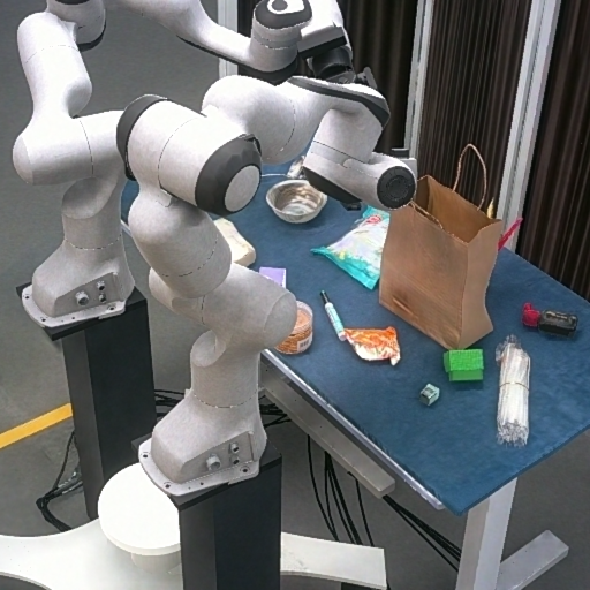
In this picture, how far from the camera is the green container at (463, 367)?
About 2.20 m
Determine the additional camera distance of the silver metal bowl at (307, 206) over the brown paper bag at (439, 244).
About 0.47 m
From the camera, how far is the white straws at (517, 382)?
About 2.17 m
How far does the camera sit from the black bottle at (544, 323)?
About 2.31 m
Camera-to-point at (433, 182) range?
About 2.28 m
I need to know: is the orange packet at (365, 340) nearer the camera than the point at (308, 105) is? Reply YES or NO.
NO
